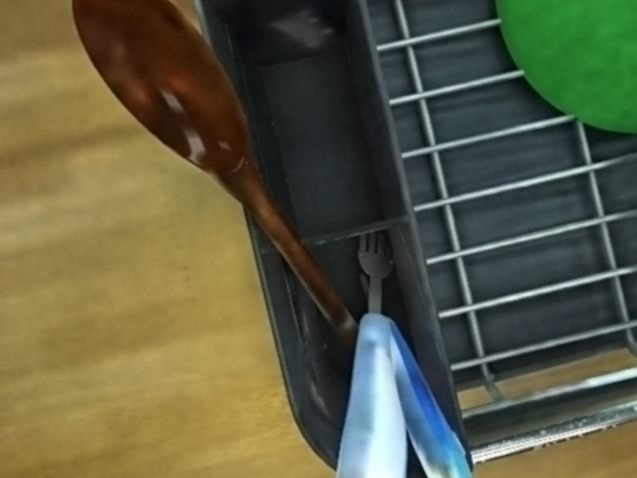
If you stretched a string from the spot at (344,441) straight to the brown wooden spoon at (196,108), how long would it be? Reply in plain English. That's roughly 12.2 cm.
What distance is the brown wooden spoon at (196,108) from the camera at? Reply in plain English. About 16.0 cm from the camera.
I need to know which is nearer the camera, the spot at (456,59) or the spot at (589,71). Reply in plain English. It's the spot at (589,71).
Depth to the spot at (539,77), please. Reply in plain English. I'd say 27.7 cm.
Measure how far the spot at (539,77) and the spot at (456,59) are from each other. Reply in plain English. Somewhere around 4.9 cm.
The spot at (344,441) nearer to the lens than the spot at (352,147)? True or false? true
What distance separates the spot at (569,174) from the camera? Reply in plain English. 28.1 cm.
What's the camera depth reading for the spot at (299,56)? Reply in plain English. The spot at (299,56) sits about 27.7 cm away.
